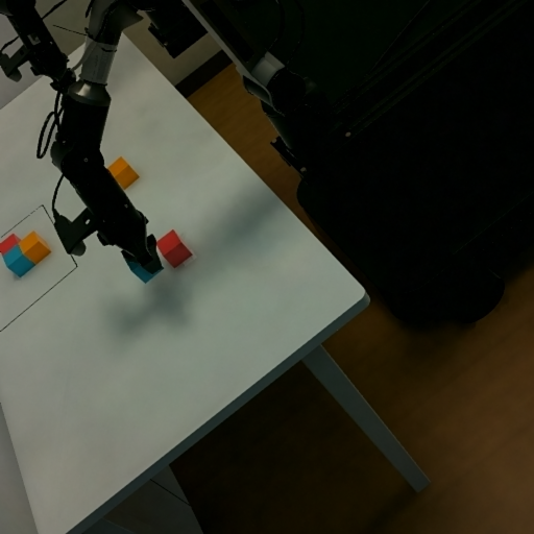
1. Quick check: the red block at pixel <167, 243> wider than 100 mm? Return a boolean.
false
